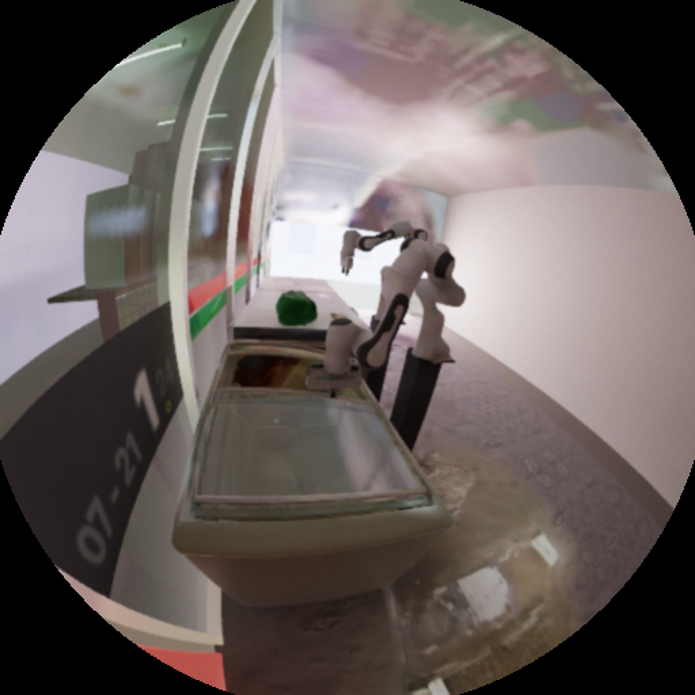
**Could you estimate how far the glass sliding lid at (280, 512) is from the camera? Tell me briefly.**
Its depth is about 454 millimetres.

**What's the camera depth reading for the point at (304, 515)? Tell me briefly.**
Maybe 463 millimetres.

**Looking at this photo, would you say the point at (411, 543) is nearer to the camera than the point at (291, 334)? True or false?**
True.

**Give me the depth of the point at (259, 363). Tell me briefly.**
It's roughly 1247 millimetres from the lens.

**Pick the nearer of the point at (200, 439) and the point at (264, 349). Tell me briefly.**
It's the point at (200, 439).

